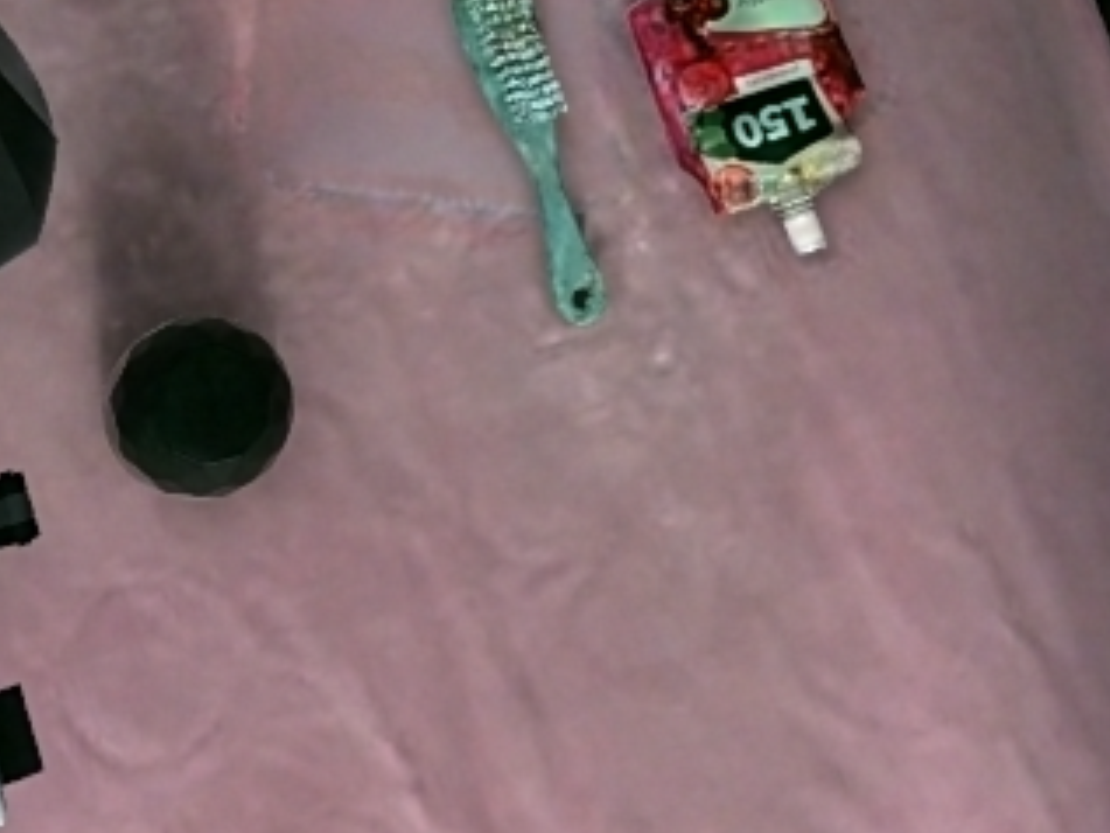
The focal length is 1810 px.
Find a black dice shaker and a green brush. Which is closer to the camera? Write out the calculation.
Black dice shaker: pixel (173, 386), depth ≈ 69.7 cm
Green brush: pixel (488, 33), depth ≈ 81.5 cm
Depths: 69.7 < 81.5
Answer: black dice shaker
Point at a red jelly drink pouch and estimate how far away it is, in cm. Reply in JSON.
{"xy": [705, 50], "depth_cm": 81.0}
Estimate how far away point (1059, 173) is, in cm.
88.3
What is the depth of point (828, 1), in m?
0.855
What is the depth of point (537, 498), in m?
0.796
